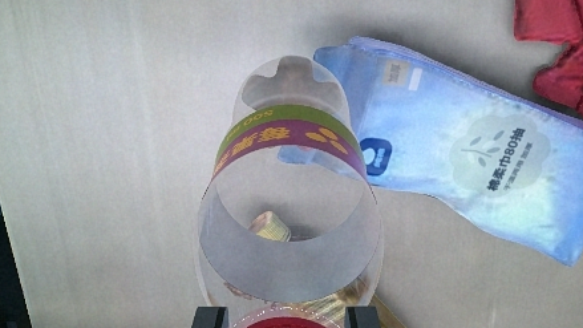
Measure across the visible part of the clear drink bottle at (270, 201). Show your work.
Physical span ≈ 5.3 cm
Opposite edges: (201, 201), (377, 203)
Apparent span = √((377 − 201)² + (203 − 201)²) = 176 px
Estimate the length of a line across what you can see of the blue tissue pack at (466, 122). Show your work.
Physical span ≈ 9.2 cm
Opposite edges: (435, 198), (483, 82)
Apparent span = √((483 − 435)² + (198 − 82)²) = 126 px
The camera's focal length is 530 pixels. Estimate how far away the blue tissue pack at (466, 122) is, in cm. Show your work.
Distance = focal length × physical span / apparent span = 530 × 9.2 / 126 = 38.7 cm
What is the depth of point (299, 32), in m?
0.43
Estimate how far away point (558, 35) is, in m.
0.42
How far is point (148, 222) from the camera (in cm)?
49.5
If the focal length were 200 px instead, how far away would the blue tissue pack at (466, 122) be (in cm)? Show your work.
Distance = focal length × physical span / apparent span = 200 × 9.2 / 126 = 14.6 cm
